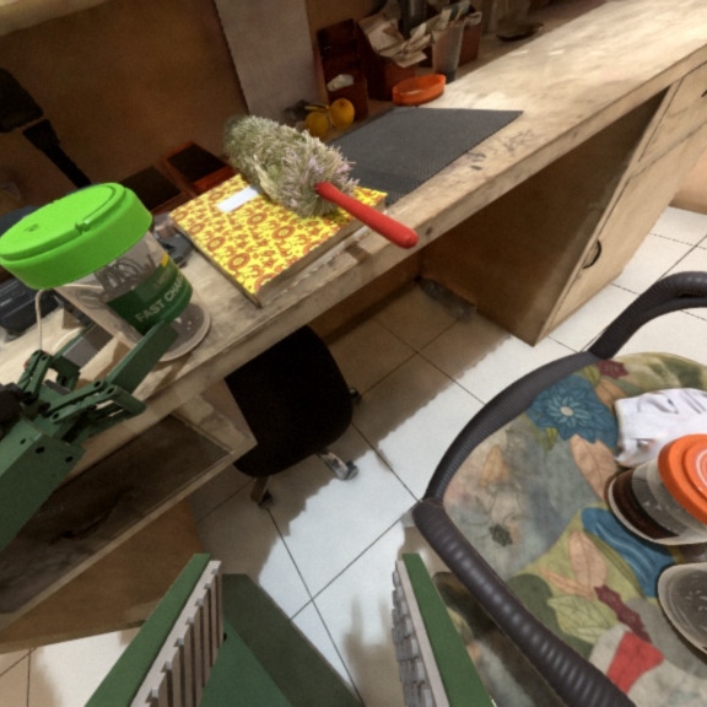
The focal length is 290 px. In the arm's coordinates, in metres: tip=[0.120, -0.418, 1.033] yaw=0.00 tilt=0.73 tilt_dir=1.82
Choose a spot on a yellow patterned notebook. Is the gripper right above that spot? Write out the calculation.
Yellow patterned notebook: at (237, 236)
Going straight down, the gripper lands at: (402, 575)
Gap right in the picture ≈ -0.148 m
Gap up in the picture ≈ 0.377 m
Picture right, in the arm's axes = (cos(yaw), sin(yaw)) = (cos(0.00), sin(0.00)) = (1.000, 0.000)
Picture up, in the arm's axes = (-sin(yaw), cos(yaw)) = (0.000, 1.000)
Move = gap right · picture right + gap up · picture up = -0.148 · (1.000, 0.000) + 0.377 · (0.000, 1.000) = (-0.148, 0.377) m
New position = tip + move = (0.120, -0.418) + (-0.148, 0.377) = (-0.028, -0.041) m
Distance to move = √((-0.148)² + 0.377²) = 0.405 m
Lined up (within 0.02 m)? 0.405 ≥ 0.02, so no
